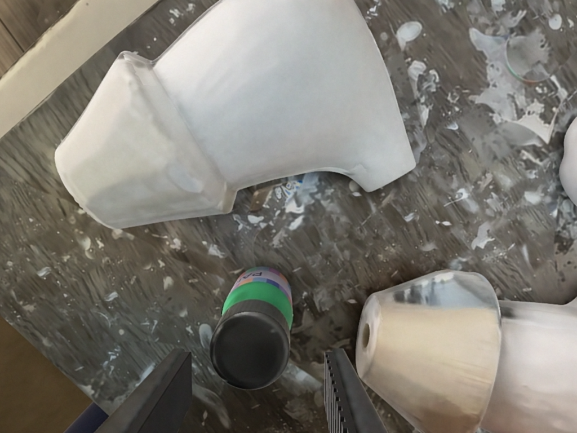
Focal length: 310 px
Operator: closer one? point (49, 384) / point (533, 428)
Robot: It looks like point (533, 428) is nearer.
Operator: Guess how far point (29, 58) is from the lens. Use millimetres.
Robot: It's about 240 millimeters away.
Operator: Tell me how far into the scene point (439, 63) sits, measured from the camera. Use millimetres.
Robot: It's about 211 millimeters away.
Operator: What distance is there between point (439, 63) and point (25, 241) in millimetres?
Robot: Somewhere around 305 millimeters.
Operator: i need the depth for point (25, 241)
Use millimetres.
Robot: It's roughly 213 millimeters from the lens.
